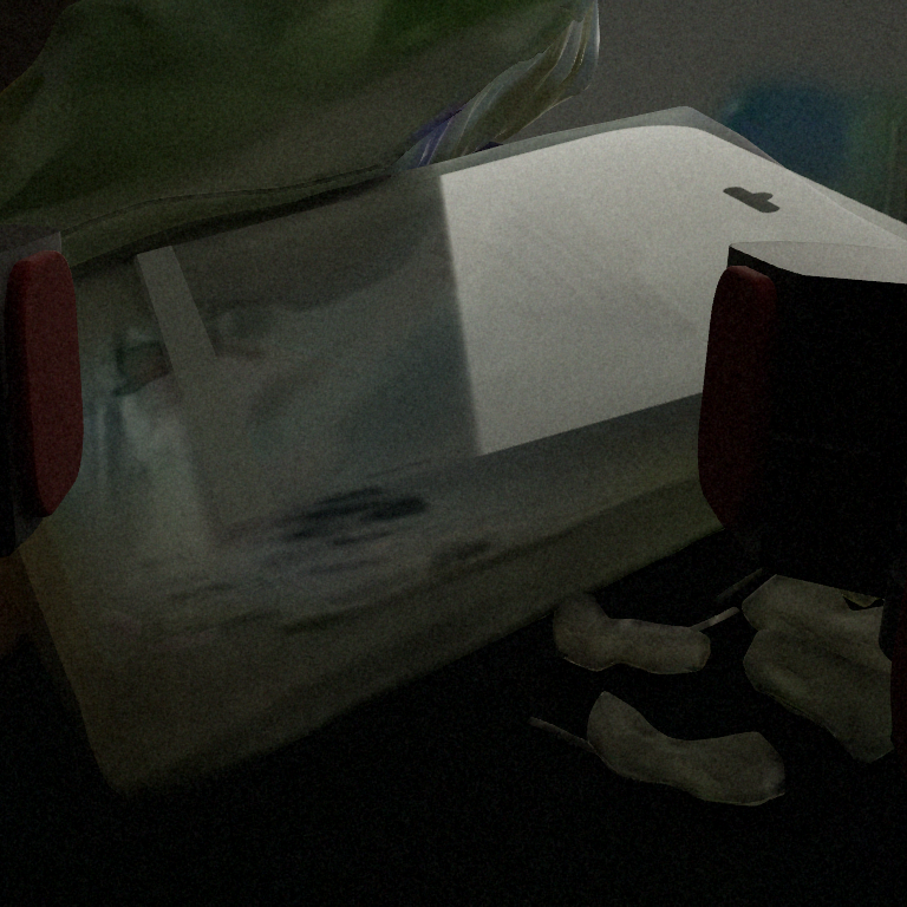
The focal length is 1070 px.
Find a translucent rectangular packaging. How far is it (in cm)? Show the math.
Location: (494, 288)
Opposite edges: (175, 393), (854, 199)
Size in pixels = sqrt((854 - 175)^2 + (393 - 199)^2) = 706 px
Real size ≈ 19.0 cm
Depth = focal length * real size / size in pixels = 1070 * 19.0 / 706 = 28.8 cm
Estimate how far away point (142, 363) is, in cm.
29.1
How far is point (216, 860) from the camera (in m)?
0.195
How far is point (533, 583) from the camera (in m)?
0.219
